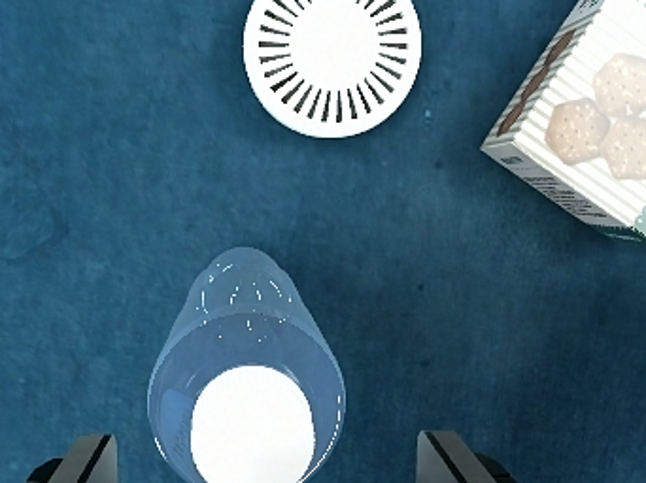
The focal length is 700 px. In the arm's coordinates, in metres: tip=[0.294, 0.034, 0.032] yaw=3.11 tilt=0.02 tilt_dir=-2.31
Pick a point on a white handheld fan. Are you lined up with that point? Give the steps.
White handheld fan: at (331, 16)
Going straight down, the gripper lands at: (263, 435)
Offset right in the picture ≈ 0.041 m
Offset up in the picture ≈ 0.146 m
Picture right, in the arm's axes = (cos(yaw), sin(yaw)) = (cos(3.11), sin(3.11)) = (-1.000, 0.032)
Picture up, in the arm's axes = (-sin(yaw), cos(yaw)) = (-0.032, -1.000)
Move = offset right × picture right + offset up × picture up = 0.041 × (-1.000, 0.032) + 0.146 × (-0.032, -1.000) = (-0.046, -0.145) m
Target = tip + move = (0.294, 0.034) + (-0.046, -0.145) = (0.248, -0.111) m
Distance to move = √((-0.046)² + (-0.145)²) = 0.152 m
Lined up (within 0.02 m)? 0.152 ≥ 0.02, so no
